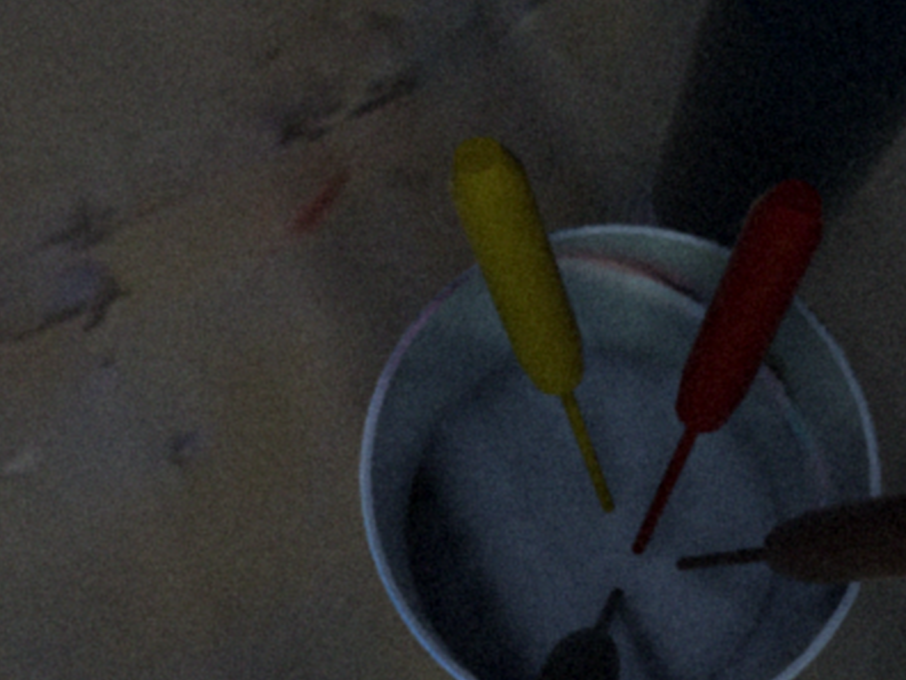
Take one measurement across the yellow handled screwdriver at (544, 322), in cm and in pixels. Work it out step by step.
Physical span: about 1.7 cm
Edges: (508, 338), (573, 311)
Span in pixels = sqrt((573 - 508)^2 + (338 - 311)^2) = 70 px
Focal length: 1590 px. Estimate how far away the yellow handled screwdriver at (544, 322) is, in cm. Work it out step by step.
Depth = focal length * physical span / span in pixels = 1590 * 1.7 / 70 = 38.6 cm
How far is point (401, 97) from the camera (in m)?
0.506
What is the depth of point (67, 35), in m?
0.507
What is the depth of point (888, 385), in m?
0.490
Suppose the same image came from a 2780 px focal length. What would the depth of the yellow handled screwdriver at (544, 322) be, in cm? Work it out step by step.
Depth = focal length * physical span / span in pixels = 2780 * 1.7 / 70 = 67.5 cm
